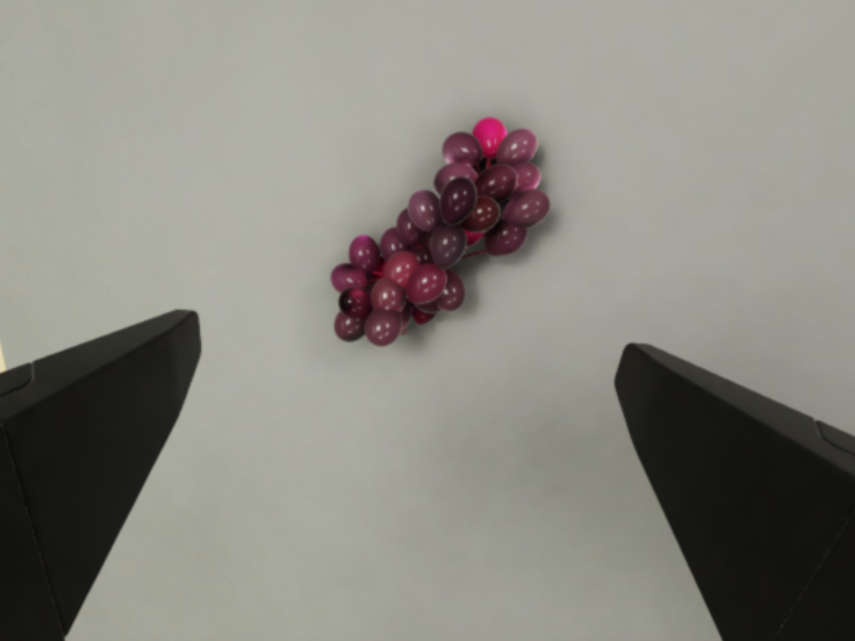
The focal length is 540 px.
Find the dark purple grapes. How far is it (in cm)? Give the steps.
Position in the image: (378, 303)
Edges: (346, 342), (535, 136)
Apparent span = √((535 - 346)² + (342 - 136)²) = 280 px
Physical span ≈ 13.6 cm
Distance = focal length · physical span / apparent span = 540 · 13.6 / 280 = 26.2 cm
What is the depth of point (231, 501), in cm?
34.0
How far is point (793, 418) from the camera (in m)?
0.077
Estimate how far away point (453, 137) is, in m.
0.267
